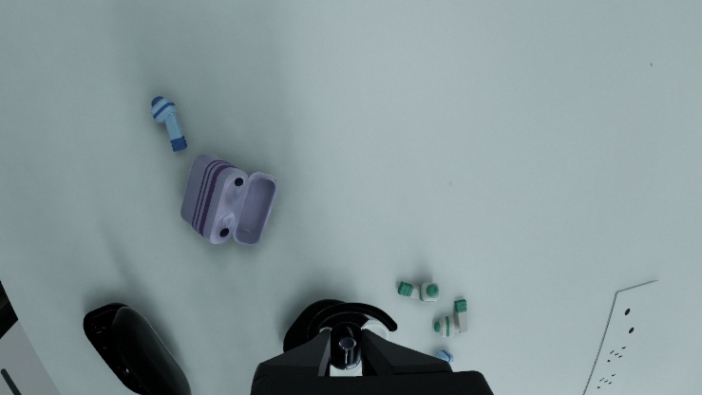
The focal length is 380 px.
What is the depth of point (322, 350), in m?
0.133
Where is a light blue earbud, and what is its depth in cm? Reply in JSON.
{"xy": [164, 106], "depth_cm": 20.5}
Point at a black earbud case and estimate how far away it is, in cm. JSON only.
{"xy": [139, 345], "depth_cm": 21.9}
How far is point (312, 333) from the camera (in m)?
0.181
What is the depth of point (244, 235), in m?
0.244
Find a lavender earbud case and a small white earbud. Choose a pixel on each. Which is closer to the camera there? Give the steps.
Lavender earbud case: pixel (246, 207), depth ≈ 23.9 cm
Small white earbud: pixel (461, 325), depth ≈ 28.3 cm
Depths: 23.9 < 28.3
Closer to the camera: lavender earbud case
